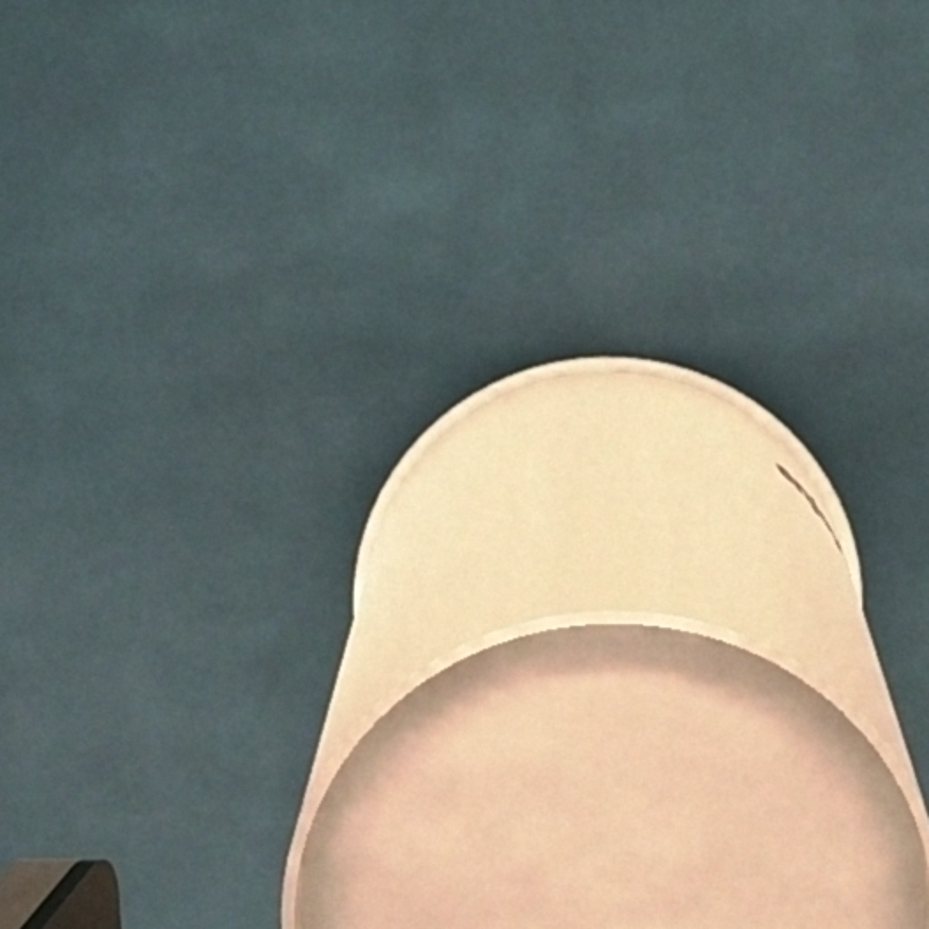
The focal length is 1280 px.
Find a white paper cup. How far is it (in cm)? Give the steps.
Pixel: (614, 698)
Endpoints: (321, 735), (902, 735)
Span in pixels = 902 − 321 = 581 px
True span ≈ 4.6 cm
Depth = focal length × true span ÷ span in pixels = 1280 × 4.6 ÷ 581 = 10.1 cm
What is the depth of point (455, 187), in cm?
17.9
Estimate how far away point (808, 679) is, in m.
0.099
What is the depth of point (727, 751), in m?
0.105
